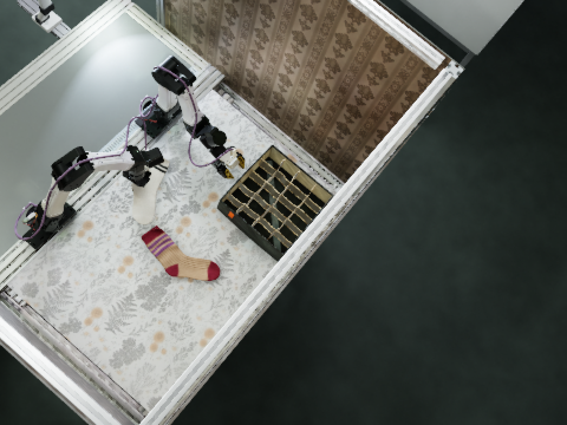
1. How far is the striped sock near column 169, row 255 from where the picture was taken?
about 7.4 feet
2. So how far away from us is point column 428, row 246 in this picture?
about 10.8 feet
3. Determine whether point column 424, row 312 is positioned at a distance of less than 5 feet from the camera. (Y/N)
N
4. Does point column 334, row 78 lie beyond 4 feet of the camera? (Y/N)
Y
